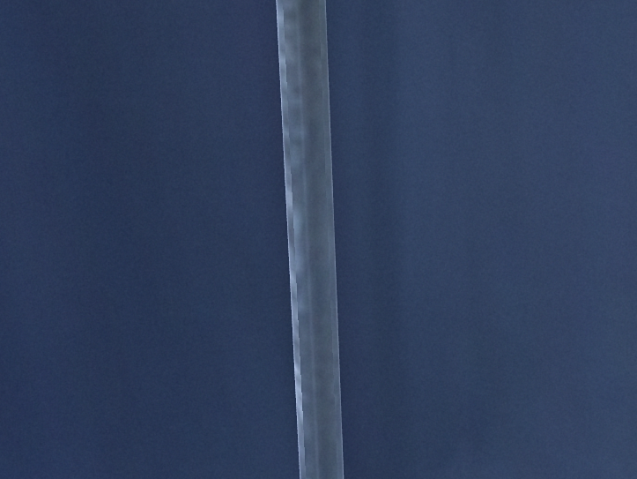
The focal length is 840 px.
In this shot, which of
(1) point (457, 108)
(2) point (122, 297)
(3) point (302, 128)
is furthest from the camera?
(2) point (122, 297)

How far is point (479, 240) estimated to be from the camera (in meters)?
0.097

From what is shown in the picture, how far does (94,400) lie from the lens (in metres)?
0.123

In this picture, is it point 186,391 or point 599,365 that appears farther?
point 186,391

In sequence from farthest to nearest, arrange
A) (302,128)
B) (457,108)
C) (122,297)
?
(122,297)
(457,108)
(302,128)

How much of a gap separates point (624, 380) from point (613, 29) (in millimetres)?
39

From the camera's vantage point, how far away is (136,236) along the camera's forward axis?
4.45 inches

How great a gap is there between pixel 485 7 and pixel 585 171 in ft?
0.068

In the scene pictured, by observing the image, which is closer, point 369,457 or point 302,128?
point 302,128

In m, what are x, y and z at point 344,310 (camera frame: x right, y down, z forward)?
(0.003, 0.009, 0.105)

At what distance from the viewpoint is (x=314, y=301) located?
68 mm

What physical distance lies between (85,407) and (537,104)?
0.254 ft

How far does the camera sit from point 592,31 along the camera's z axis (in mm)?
87

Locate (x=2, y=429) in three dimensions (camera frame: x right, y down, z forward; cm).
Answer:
(-4.9, 2.9, 13.1)

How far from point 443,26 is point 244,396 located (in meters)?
0.055

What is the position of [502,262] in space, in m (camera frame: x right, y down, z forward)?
(0.021, 0.003, 0.097)

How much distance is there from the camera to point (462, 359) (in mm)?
102

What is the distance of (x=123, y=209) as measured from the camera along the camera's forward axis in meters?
0.113

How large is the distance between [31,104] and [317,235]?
6.3cm

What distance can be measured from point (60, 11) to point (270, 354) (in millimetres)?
52

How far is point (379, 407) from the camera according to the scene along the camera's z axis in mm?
107

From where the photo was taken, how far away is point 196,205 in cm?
10.9

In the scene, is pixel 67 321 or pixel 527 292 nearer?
pixel 527 292
